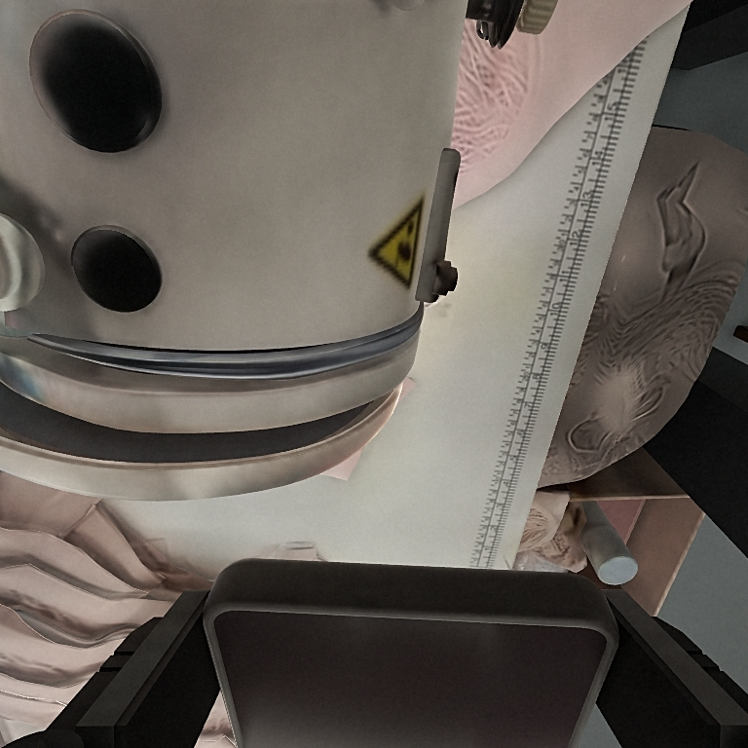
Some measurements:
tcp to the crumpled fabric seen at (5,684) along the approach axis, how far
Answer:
About 228 millimetres, forward only.
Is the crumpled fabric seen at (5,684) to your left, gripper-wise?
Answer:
yep
